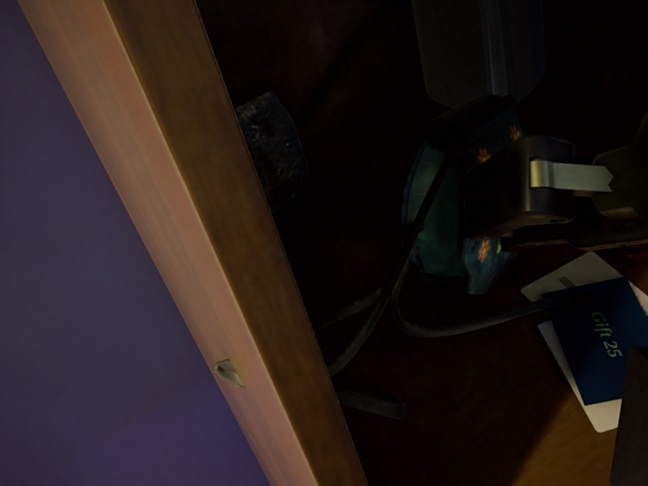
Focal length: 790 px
Hey, which is nearer the camera, point 6,37 or the white card at 604,414?
The white card at 604,414
Hey, which is nearer the camera, the dark purse at 471,127 or point 69,66?
Point 69,66
Hey, which is nearer the camera, point 254,295 or point 590,178?
Point 254,295
Hey, which is nearer the camera, point 345,169 or point 570,376?
Point 570,376
Q: distance between the white card at 604,414 and the dark purse at 471,127?
Around 16.9 centimeters
Distance from point 6,37 to point 590,178?
Around 41.5 centimeters
